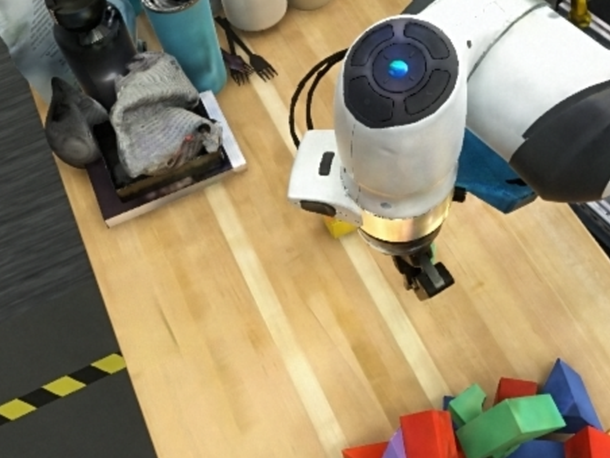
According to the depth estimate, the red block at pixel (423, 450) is 69.6 cm from the camera.
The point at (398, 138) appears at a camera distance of 43.7 cm.
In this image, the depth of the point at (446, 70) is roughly 43.2 cm.
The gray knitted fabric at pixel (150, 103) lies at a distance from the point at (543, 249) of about 52.8 cm.
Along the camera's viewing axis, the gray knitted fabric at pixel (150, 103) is 94.3 cm out.
